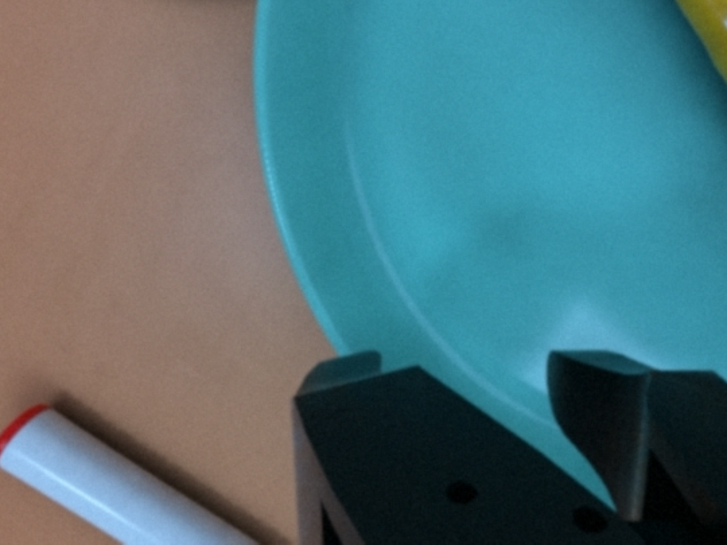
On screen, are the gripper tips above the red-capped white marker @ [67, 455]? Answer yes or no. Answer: Yes
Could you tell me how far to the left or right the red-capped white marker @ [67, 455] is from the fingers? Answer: Left by 0.108 m
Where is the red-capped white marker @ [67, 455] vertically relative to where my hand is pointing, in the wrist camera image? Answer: Down by 0.056 m
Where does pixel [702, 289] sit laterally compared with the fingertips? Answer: Right by 0.054 m
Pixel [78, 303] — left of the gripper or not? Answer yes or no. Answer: Yes
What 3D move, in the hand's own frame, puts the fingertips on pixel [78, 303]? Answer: Left by 0.110 m, down by 0.016 m and forward by 0.070 m
